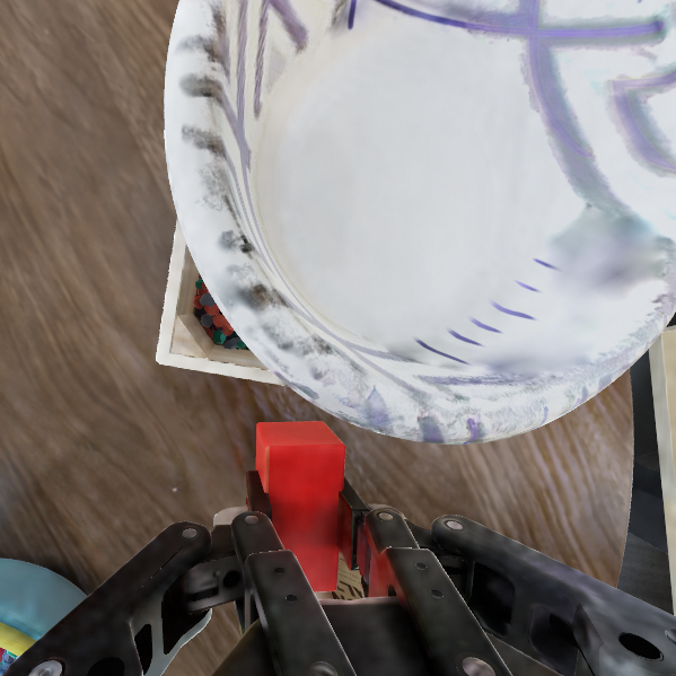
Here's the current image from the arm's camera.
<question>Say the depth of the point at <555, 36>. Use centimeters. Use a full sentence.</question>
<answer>The distance from the camera to the point at <555, 36> is 14.8 centimetres.</answer>
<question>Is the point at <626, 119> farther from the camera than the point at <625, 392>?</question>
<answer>Nope</answer>
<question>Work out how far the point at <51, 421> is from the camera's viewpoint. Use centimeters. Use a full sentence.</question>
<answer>The depth at the point at <51, 421> is 16.3 centimetres.</answer>
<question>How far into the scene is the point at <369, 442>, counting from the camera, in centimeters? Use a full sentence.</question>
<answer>In camera coordinates, the point at <369, 442> has a depth of 21.4 centimetres.</answer>
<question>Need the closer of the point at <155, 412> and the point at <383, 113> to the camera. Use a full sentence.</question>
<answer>Between the point at <383, 113> and the point at <155, 412>, the nearer to the camera turns out to be the point at <383, 113>.</answer>
